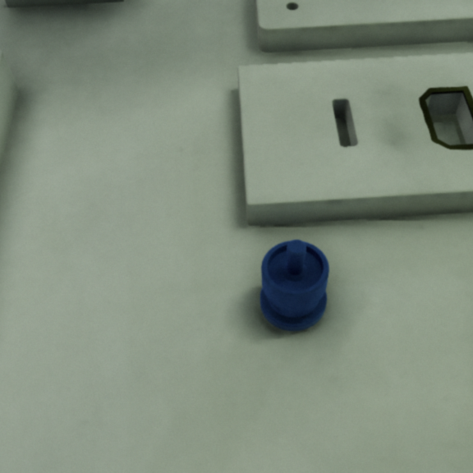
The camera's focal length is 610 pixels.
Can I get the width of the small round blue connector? 13 millimeters
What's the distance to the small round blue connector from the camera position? 127 millimeters
